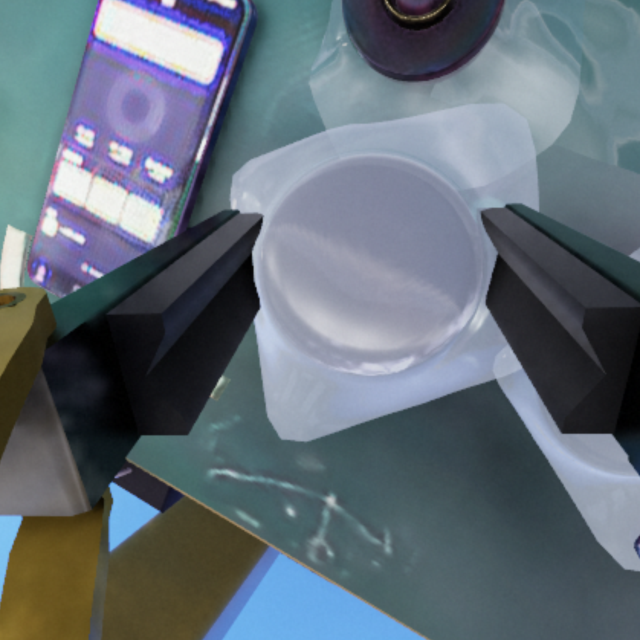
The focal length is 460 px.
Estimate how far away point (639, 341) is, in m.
0.060
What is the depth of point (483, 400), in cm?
18.5
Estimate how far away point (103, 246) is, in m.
0.213
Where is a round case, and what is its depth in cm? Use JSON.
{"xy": [382, 223], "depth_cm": 10.6}
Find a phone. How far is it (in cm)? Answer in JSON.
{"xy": [112, 136], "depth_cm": 20.5}
